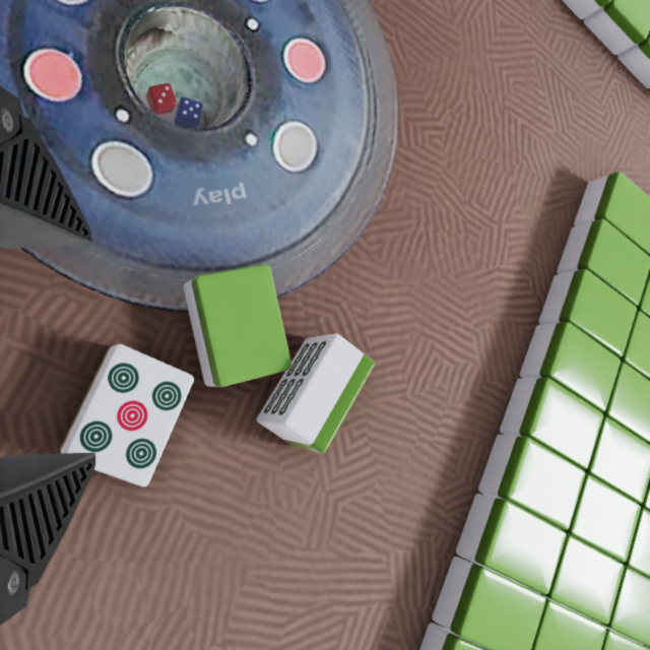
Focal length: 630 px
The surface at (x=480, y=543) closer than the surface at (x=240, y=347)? No
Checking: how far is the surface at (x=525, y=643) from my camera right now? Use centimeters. 33.3
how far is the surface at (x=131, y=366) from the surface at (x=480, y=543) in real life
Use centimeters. 20.5
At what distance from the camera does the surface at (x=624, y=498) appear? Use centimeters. 37.4
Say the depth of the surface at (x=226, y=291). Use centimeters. 27.7
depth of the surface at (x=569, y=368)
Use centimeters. 36.3
